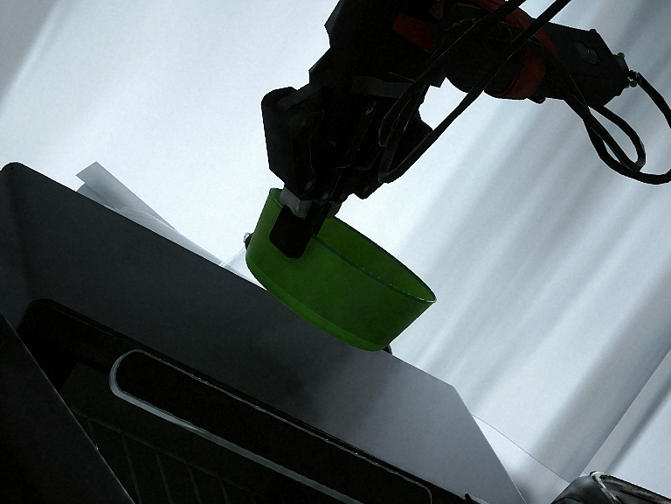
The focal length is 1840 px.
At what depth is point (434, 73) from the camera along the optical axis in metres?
0.80

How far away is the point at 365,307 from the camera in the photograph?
3.443 ft

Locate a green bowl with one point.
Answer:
(373, 289)

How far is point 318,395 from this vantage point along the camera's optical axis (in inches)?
42.48

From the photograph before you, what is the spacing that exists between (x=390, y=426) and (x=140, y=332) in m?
0.19

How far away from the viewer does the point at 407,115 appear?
32.49 inches

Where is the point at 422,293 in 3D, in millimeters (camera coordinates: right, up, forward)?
(53, -25, 1122)

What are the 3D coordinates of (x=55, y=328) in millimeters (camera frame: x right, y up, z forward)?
(-146, -40, 960)

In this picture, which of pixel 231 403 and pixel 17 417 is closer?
pixel 17 417

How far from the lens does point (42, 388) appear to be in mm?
250

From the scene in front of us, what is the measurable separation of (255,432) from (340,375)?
0.570 ft

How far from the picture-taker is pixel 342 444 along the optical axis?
1.03m

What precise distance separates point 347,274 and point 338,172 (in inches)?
2.37

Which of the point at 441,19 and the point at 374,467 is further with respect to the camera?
the point at 374,467

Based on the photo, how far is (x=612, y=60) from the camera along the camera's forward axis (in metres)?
1.00

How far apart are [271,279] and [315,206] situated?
0.186 ft

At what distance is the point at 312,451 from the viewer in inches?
38.86

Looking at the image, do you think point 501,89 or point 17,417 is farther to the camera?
point 501,89
